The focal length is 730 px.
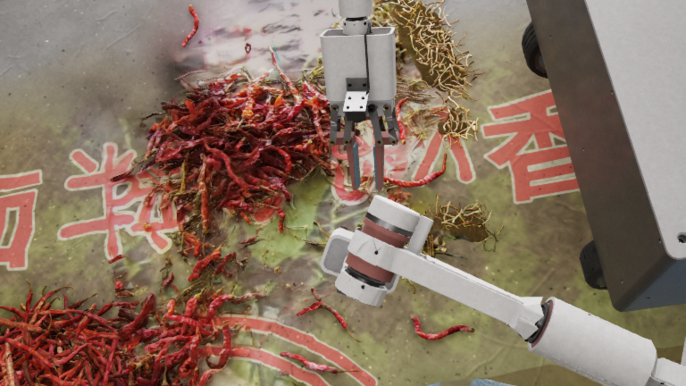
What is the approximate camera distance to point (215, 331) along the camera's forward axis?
110.5 cm

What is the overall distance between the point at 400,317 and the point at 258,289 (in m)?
0.22

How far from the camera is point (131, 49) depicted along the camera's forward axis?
1334 mm

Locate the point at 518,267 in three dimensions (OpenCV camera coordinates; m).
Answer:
(0.269, 0.114, 1.118)

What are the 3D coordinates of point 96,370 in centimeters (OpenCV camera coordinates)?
(-36.2, 26.0, 107.2)

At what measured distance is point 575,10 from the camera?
2.812ft

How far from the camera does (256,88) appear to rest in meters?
1.25

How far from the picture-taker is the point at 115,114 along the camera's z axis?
127.8cm

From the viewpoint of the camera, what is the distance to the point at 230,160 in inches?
47.39

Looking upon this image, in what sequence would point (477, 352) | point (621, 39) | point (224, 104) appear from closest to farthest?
point (621, 39) → point (477, 352) → point (224, 104)

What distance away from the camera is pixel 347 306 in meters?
1.11

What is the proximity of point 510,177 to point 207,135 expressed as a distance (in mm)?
504

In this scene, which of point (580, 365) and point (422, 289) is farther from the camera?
point (422, 289)

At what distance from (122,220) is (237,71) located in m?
0.33

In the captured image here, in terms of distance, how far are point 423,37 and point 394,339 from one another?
538 millimetres

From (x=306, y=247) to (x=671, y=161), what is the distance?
58.4cm

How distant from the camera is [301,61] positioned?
1.30 meters

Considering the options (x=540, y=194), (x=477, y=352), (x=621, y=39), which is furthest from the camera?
(x=540, y=194)

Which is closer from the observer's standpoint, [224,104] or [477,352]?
[477,352]

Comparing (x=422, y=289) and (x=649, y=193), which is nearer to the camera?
(x=649, y=193)

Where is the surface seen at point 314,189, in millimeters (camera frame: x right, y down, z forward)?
(-46, -5, 1195)

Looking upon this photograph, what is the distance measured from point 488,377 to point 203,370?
1.372 feet

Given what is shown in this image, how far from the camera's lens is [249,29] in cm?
133.8
